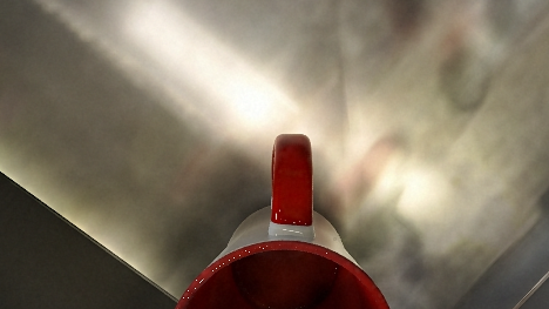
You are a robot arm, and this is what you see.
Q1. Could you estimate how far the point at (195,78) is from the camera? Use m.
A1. I'd estimate 0.262 meters.

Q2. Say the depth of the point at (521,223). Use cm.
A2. About 25.9 centimeters.

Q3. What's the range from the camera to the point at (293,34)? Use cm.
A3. Its depth is about 25.9 centimeters.

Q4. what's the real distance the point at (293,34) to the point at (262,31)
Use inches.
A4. About 0.7 inches, straight-line.

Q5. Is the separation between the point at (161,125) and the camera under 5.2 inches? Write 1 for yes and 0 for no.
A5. 0

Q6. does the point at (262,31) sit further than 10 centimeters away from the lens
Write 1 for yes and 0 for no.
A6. 1

